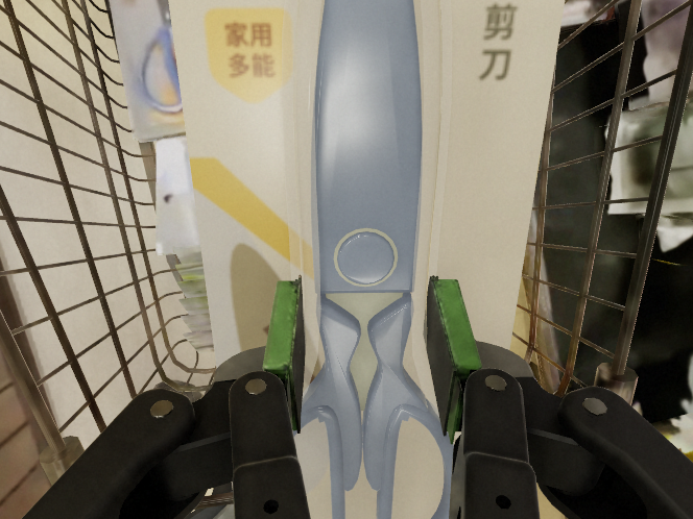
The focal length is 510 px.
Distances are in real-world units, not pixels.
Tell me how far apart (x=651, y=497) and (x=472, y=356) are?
0.043 meters

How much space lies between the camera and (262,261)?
15.0 centimetres

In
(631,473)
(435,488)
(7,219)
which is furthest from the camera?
(7,219)

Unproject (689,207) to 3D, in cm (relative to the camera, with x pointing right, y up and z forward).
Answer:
(50.9, 7.7, 76.6)

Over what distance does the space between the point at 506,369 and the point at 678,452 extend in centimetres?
3.6

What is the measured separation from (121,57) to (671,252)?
0.875 metres

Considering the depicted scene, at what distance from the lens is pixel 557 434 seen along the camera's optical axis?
10.4 centimetres

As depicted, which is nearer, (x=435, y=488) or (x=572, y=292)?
(x=435, y=488)

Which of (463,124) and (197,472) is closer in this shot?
(197,472)

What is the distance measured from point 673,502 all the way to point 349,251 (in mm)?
88

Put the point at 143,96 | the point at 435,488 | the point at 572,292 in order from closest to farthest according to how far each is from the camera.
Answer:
the point at 435,488, the point at 572,292, the point at 143,96

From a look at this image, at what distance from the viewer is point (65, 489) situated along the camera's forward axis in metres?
0.088

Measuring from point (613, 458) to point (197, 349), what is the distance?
490 mm

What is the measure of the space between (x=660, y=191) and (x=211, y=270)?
0.261 metres

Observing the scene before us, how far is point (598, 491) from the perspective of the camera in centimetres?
11.2

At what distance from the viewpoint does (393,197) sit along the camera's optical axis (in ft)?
0.446

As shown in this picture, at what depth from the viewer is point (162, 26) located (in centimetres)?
52.2

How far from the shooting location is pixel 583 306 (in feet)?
1.217

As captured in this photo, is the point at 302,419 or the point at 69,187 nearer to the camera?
the point at 302,419

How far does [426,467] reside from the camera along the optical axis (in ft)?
0.609

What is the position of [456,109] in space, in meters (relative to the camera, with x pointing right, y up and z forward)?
(0.029, 0.039, 0.134)

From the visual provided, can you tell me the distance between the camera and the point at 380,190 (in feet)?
0.443

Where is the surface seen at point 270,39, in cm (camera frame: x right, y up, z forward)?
(-1.9, 5.4, 12.6)
